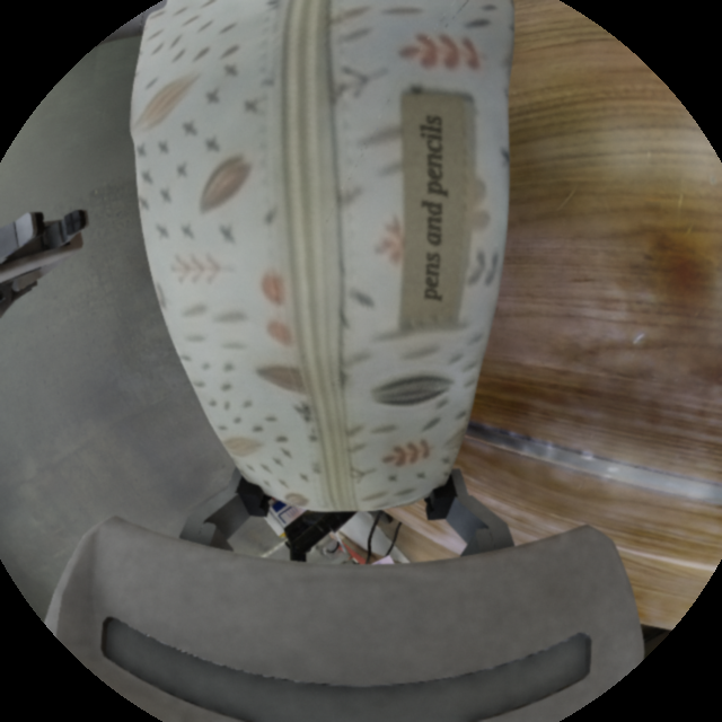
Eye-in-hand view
[request] How far away does the white pouch at (x=310, y=333) sit from the point where this was shot? Answer in centimetres. Roughly is fine. Don't use digits.
[reply] six centimetres
[request] I want to know how far pixel (x=218, y=336) is from the camera. Answer in centimetres. Roughly is fine. Don't use digits.
[reply] six centimetres
[request] what is distance of pixel (x=511, y=640) to the camera
Answer in centimetres. Roughly is fine. Don't use digits.
[reply] four centimetres
[request] Depth estimate for pixel (x=264, y=150), please. Answer in centimetres. Roughly is fine. Don't use digits.
[reply] four centimetres
[request] distance camera pixel (x=590, y=485)
Answer in centimetres. Roughly is fine. Don't use digits.
[reply] sixteen centimetres
[request] For this image, determine the depth of pixel (x=654, y=397). Answer in centimetres. Roughly is fine. Don't use digits.
[reply] eleven centimetres
[request] Depth reading at pixel (x=273, y=395)? Answer in centimetres. Roughly is fine. Don't use digits.
[reply] eight centimetres
